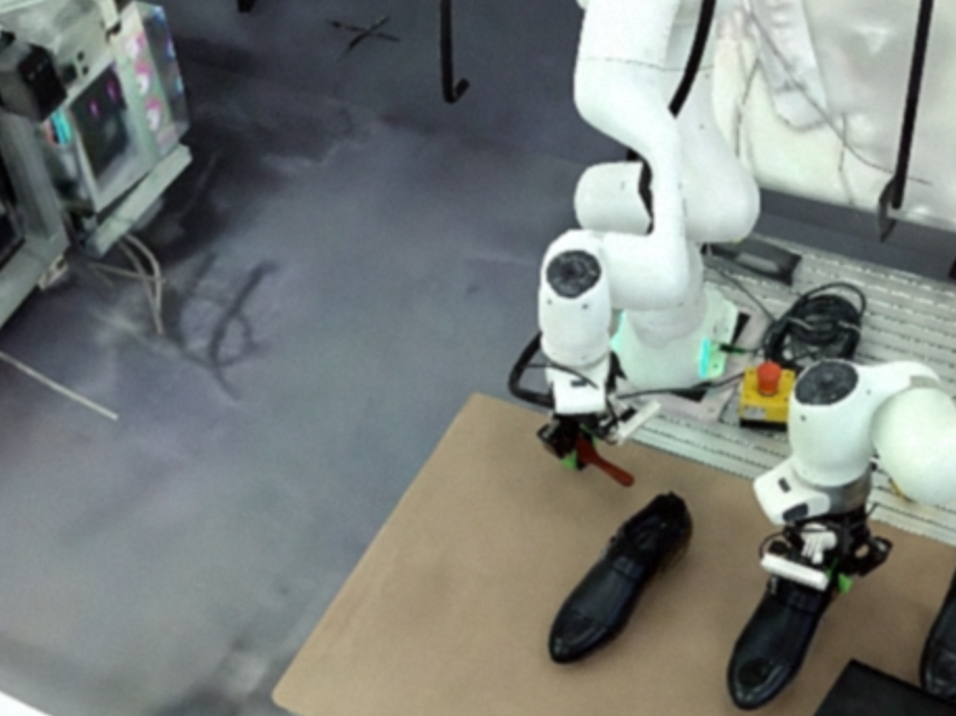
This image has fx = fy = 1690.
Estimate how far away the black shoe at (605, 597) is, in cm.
224.8
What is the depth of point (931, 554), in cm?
223.5
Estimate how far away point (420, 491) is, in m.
2.42
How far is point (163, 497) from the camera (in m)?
3.65
